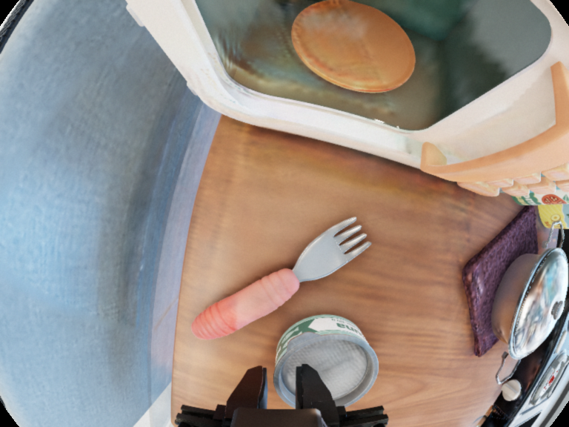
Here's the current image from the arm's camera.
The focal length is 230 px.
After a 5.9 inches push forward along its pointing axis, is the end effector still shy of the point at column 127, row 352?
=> no
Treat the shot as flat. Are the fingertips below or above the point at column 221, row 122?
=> In the shot, the fingertips are below the point at column 221, row 122.
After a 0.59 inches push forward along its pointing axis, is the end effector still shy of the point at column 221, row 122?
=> yes
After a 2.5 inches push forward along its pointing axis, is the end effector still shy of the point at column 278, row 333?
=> no
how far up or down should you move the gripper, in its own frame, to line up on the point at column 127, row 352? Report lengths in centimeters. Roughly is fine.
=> Move 6 centimeters down.
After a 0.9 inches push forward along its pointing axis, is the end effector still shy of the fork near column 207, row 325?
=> no
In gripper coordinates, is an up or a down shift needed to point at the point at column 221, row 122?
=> Move the gripper up.
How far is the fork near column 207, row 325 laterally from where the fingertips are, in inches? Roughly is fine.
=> Approximately 2 inches to the left.
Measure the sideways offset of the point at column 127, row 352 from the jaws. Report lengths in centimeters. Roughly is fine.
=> 18 centimeters to the left.
